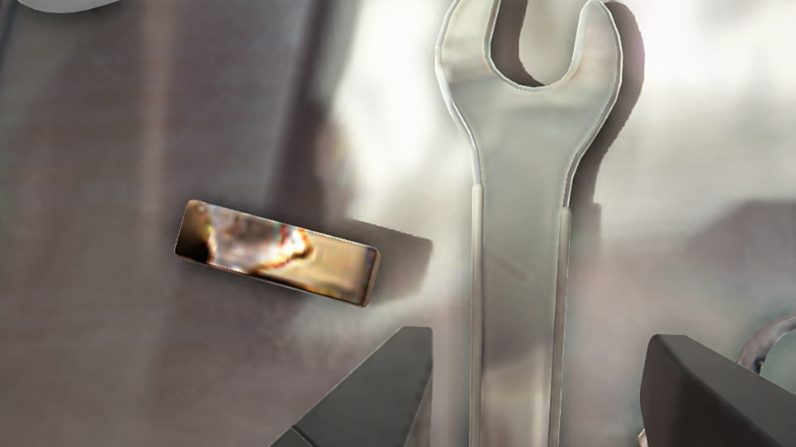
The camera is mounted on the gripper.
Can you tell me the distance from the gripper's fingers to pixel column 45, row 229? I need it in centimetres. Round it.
8
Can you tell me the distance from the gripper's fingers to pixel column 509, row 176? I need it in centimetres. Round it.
3
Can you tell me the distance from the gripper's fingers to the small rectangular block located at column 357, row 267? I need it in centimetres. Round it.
3
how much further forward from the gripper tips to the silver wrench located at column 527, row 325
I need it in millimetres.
14
